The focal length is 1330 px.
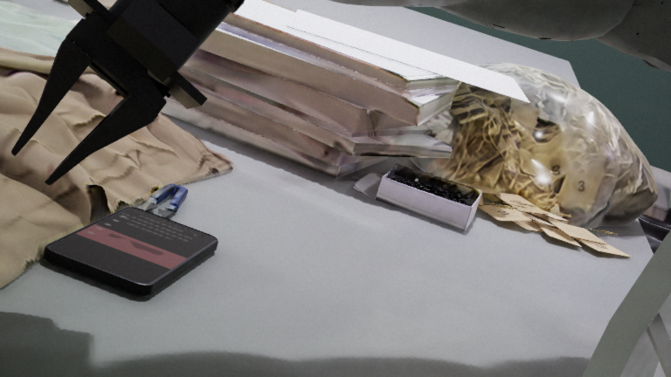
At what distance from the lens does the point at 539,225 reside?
1481 mm

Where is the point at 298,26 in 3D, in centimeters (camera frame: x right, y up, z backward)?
(-4.2, 18.3, -149.6)

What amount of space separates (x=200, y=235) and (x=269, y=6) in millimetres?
641

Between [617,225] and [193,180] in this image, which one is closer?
[193,180]

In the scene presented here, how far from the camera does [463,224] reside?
4.473ft

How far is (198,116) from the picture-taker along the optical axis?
4.767 ft

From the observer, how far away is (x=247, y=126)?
144.0 cm

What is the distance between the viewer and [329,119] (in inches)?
55.18

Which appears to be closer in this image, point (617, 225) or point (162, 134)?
point (162, 134)

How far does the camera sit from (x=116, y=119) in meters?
0.796

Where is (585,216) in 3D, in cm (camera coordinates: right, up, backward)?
(29.1, -3.3, -154.1)

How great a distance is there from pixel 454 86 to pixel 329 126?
0.223 meters

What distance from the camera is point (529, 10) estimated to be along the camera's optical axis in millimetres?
953

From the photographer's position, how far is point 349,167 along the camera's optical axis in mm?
1450

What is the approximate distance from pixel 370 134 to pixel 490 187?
0.197 m

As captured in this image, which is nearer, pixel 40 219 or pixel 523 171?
pixel 40 219

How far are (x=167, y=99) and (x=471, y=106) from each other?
0.369 meters
